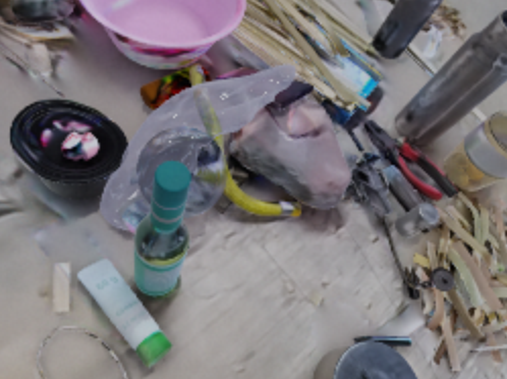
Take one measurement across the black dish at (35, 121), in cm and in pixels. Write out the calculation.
Physical size ≈ 12.2 cm
Edges: (16, 114), (111, 173)
Size in the image = √((111 - 16)² + (173 - 114)²) = 112 px
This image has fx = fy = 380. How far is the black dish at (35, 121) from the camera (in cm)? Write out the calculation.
Depth = focal length · physical size / size in the image = 380 · 12.2 / 112 = 41.4 cm
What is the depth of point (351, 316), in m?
0.483
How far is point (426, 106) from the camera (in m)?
0.581
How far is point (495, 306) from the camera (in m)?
0.522
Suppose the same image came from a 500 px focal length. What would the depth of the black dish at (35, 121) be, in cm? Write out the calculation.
Depth = focal length · physical size / size in the image = 500 · 12.2 / 112 = 54.5 cm
